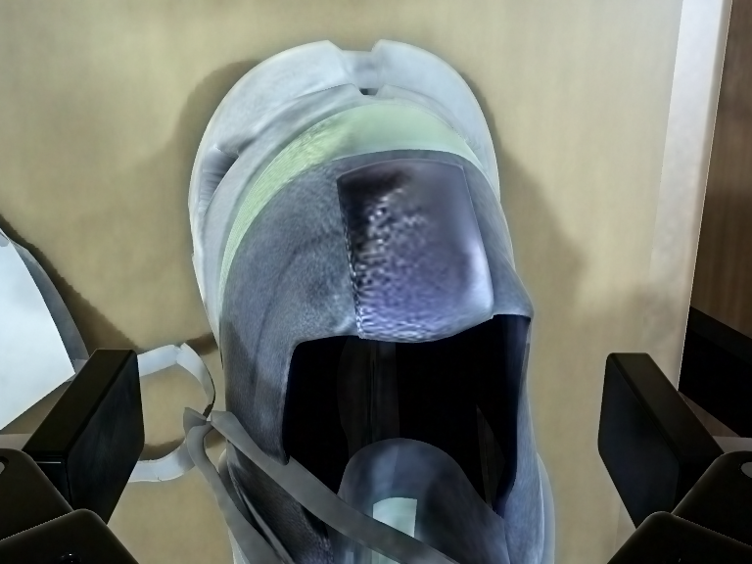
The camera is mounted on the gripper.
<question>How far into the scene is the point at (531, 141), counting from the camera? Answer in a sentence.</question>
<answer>The point at (531, 141) appears at a camera distance of 0.243 meters.</answer>
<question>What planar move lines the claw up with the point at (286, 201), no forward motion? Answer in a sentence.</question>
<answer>For a straight-on approach to the point at (286, 201), shift the end effector 0.017 meters to the left and 0.031 meters up.</answer>
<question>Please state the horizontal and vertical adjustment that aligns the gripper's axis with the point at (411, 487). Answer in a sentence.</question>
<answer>Before approaching the point at (411, 487), the arm must first move 0.010 meters to the right and 0.036 meters down.</answer>
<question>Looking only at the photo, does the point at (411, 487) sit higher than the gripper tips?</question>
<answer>No.</answer>
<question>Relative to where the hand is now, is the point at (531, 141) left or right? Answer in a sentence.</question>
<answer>To reach the point at (531, 141), the hand has to go right.</answer>
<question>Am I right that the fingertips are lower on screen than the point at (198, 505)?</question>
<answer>No.</answer>
